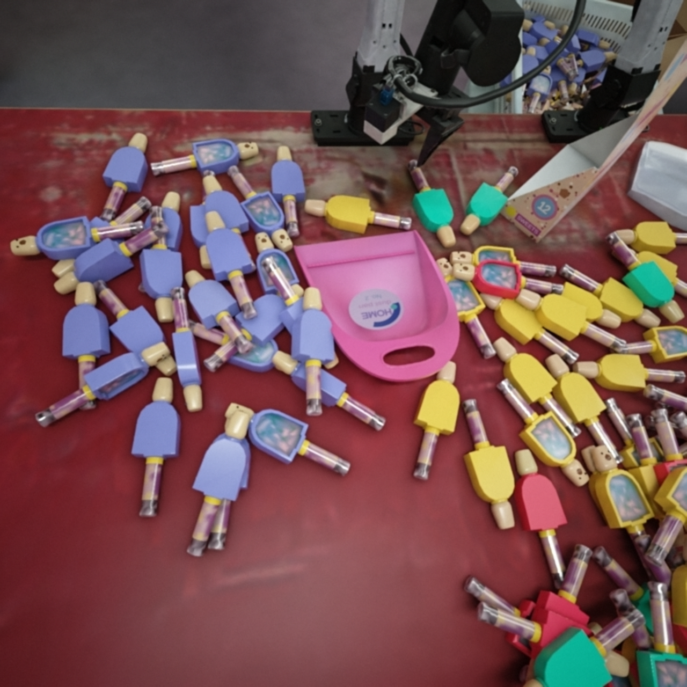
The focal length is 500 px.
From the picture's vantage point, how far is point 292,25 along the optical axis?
200.7 centimetres

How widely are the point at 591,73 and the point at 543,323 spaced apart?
1199mm

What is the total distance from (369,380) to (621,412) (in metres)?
0.404

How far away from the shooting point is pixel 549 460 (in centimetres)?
74.7

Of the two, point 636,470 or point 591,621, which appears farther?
point 636,470

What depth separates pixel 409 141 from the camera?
38.39 inches

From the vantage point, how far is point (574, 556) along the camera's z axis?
2.223ft

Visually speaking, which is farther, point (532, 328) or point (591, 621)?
point (532, 328)

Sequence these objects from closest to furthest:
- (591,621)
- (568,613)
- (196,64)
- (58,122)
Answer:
1. (568,613)
2. (591,621)
3. (58,122)
4. (196,64)

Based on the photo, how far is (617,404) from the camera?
82.1 centimetres

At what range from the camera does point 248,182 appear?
87.9 cm

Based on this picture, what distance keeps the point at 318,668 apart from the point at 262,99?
5.899ft

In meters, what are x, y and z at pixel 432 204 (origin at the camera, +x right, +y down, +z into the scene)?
(0.162, -0.253, 0.902)

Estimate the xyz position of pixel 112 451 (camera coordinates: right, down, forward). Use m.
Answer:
(-0.321, 0.151, 0.693)

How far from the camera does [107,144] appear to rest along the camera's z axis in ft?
2.935

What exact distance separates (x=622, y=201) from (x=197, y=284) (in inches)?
33.16

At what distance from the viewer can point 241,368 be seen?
0.763m
